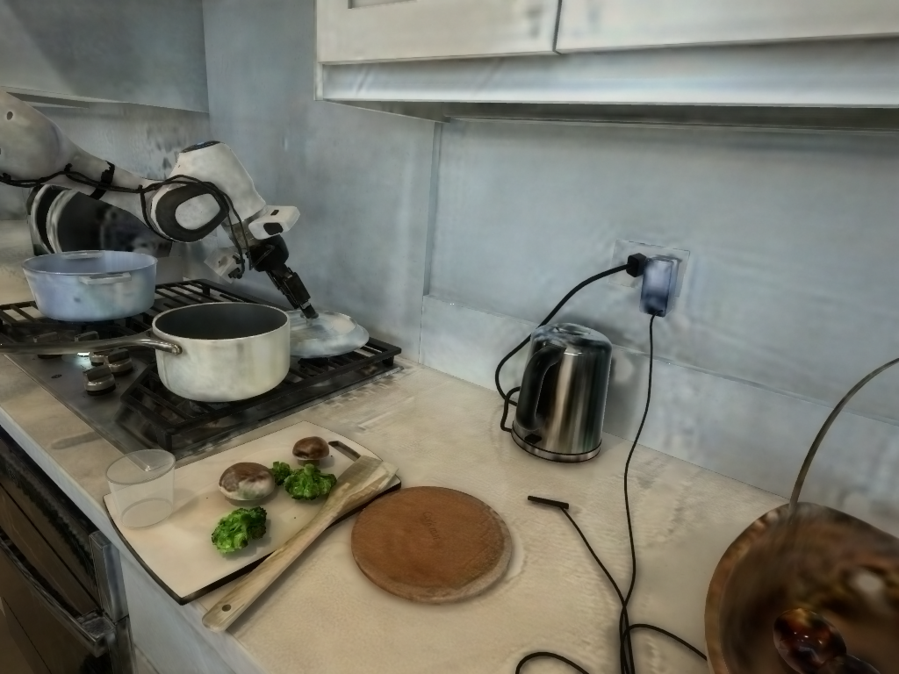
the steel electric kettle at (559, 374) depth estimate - 75 cm.
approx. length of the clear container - 9 cm.
